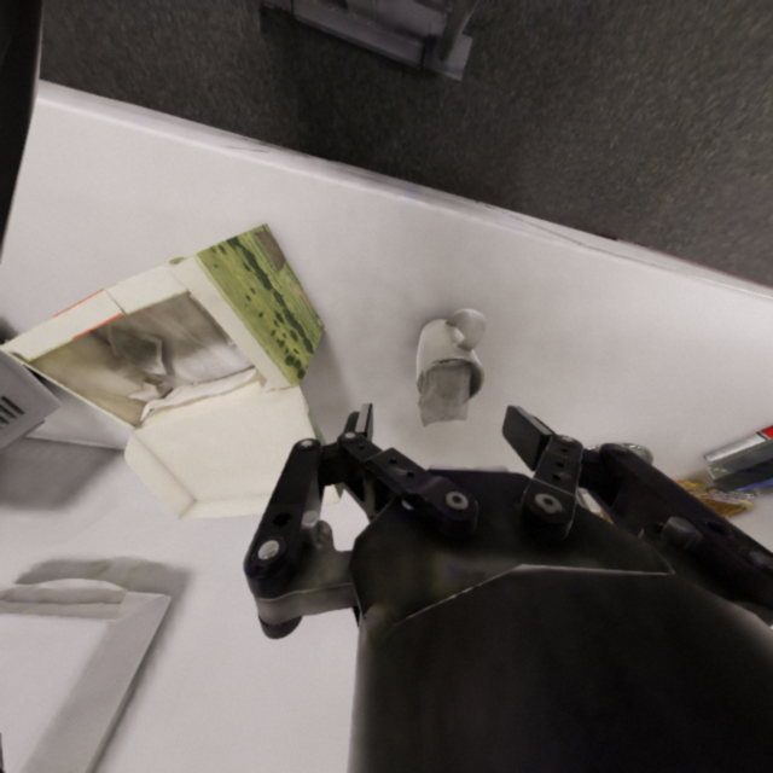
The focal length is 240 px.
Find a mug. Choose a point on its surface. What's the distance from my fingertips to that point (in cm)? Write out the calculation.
Where the fingertips would meet: pixel (435, 410), depth ≈ 16.9 cm
Mug: pixel (446, 347), depth ≈ 25.1 cm
Forward = object depth - fingertip depth = 25.1 - 16.9 = 8.2 cm
Right of the fingertips ≈ 2.9 cm
Down from the fingertips ≈ -5.7 cm
Distance = √(forward² + right² + down²) = √(8.2² + 2.9² + (-5.7)²) = 10.4 cm
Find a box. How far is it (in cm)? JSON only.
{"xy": [228, 451], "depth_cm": 29.8}
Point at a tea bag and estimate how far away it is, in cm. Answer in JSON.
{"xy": [443, 378], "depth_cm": 24.7}
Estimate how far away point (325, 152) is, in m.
0.869
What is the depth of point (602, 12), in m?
0.664
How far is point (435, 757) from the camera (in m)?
0.027
